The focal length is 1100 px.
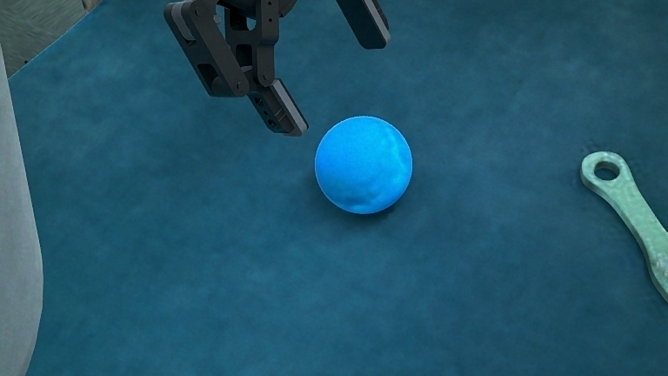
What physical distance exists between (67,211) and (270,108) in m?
0.203

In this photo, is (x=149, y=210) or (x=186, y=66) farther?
(x=186, y=66)

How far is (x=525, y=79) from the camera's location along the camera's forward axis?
0.800 metres

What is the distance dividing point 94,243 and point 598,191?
33.5cm

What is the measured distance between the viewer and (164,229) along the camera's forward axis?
0.736 metres

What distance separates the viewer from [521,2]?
851 mm

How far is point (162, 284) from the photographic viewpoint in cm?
70.8

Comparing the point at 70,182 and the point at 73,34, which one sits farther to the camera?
the point at 73,34

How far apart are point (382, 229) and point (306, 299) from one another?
0.236 feet

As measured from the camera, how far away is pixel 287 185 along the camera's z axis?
75.2 cm

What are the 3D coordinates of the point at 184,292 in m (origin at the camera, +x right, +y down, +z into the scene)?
(-0.095, 0.066, 0.703)

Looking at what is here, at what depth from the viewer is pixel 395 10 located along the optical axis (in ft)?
2.802

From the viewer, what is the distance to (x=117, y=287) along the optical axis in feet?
2.325

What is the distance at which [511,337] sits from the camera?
0.667m

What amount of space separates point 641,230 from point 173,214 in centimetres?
30.6

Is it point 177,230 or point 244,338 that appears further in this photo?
point 177,230

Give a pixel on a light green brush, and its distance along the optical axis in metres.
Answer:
(632, 199), 0.714 metres

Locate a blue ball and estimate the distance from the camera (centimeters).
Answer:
(370,147), 68.8 centimeters

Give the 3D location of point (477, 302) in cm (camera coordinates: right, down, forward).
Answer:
(8.9, 7.1, 68.4)
